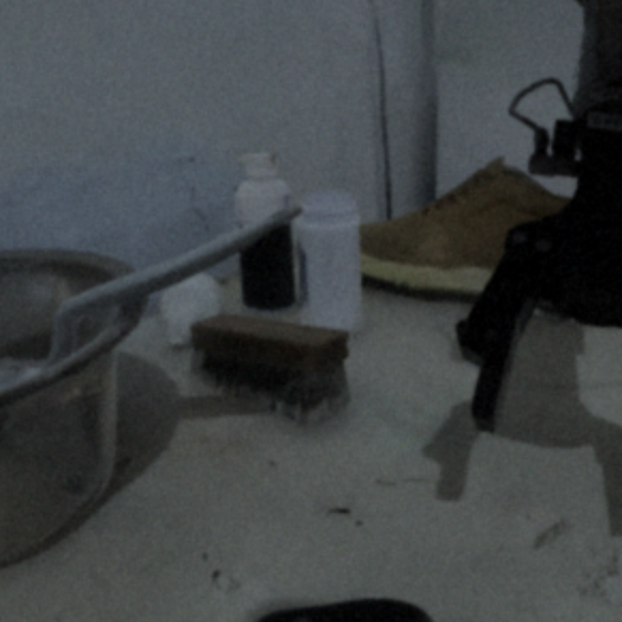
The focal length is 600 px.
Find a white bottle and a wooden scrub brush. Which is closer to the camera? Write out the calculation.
White bottle: at (338, 234), depth ~ 42.0 cm
Wooden scrub brush: at (246, 360), depth ~ 34.0 cm
Compare the depths: 34.0 < 42.0
Answer: wooden scrub brush
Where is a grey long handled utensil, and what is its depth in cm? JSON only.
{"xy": [148, 278], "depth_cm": 23.5}
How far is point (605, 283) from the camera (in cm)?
19.6
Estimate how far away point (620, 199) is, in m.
0.215
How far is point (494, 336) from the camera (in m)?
0.204
